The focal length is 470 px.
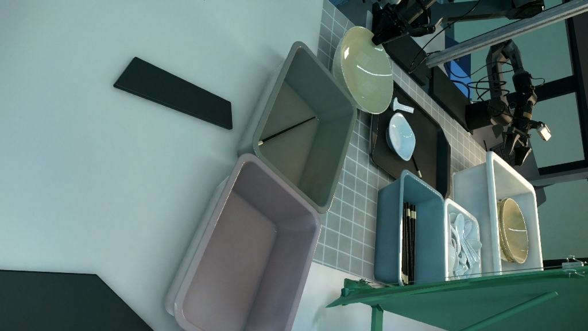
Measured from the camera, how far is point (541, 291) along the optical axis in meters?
0.89

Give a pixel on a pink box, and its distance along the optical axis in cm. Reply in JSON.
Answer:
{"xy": [247, 249], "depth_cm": 87.2}

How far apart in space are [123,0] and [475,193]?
3.897 ft

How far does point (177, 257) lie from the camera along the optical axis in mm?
769

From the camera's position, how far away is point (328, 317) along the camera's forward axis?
1.01 meters

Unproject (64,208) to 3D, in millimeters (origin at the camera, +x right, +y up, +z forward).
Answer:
(-318, -59, 655)

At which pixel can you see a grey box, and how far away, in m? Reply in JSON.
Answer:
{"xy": [318, 176], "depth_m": 0.994}

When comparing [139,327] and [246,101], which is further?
[246,101]

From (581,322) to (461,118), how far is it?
0.82 m

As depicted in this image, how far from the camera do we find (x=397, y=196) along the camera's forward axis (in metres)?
1.17

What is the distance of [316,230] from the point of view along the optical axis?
89.1 centimetres

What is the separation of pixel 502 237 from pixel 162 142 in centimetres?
121.4

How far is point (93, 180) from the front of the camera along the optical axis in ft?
2.27

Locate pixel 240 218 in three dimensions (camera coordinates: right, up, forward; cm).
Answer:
(-9.8, -9.7, 87.6)

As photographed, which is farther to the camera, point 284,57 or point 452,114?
point 452,114

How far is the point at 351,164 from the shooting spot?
1.18 m

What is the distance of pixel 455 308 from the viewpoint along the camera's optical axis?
3.568 ft

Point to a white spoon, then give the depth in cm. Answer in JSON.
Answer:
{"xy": [460, 222], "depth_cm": 138.5}

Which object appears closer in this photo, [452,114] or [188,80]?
[188,80]

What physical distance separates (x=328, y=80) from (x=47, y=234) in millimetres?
634

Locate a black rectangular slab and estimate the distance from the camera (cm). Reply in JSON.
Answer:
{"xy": [172, 94], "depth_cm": 81.3}
